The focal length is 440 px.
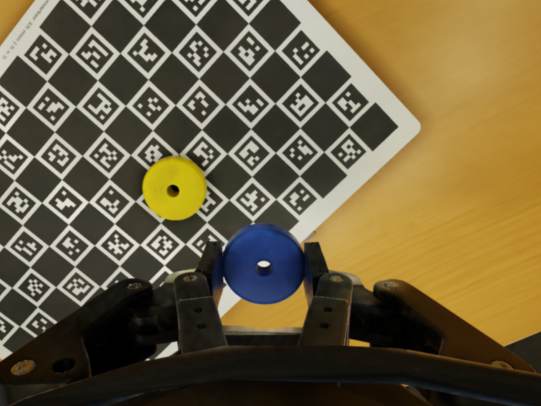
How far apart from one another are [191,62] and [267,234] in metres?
0.111

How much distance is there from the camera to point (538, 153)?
29.0 centimetres

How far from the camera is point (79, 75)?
0.242 metres

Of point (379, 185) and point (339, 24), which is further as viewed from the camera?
point (379, 185)

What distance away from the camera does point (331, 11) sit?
0.824ft

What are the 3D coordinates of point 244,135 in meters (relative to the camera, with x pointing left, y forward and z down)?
(0.015, 0.253, -0.039)

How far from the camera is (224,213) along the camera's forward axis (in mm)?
267

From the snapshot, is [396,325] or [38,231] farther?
[38,231]

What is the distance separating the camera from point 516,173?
29.4cm

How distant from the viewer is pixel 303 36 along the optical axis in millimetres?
238

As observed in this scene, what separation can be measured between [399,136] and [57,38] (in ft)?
0.654

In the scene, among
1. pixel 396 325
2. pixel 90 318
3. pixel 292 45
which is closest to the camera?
pixel 90 318

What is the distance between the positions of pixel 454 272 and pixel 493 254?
0.096 ft

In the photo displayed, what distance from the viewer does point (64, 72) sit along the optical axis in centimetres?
24.1

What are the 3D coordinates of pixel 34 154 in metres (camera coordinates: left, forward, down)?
(0.139, 0.254, -0.029)

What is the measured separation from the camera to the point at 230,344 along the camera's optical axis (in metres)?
0.125

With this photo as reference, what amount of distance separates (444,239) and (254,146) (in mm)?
151
